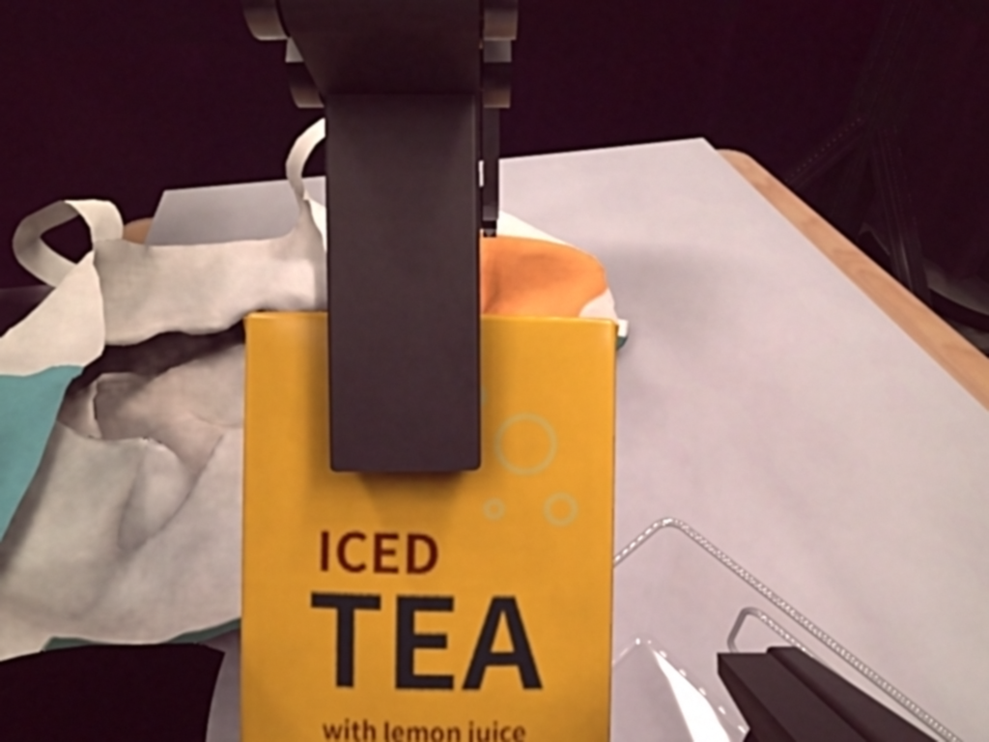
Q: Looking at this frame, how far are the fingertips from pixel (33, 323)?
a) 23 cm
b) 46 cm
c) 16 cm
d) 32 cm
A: d
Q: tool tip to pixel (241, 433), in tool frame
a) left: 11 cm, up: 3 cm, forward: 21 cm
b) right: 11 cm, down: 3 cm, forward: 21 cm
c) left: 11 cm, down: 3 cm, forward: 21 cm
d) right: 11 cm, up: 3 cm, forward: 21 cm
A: a
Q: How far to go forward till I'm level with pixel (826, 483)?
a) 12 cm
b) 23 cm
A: b
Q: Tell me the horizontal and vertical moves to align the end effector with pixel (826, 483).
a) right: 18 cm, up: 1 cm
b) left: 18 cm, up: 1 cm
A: a
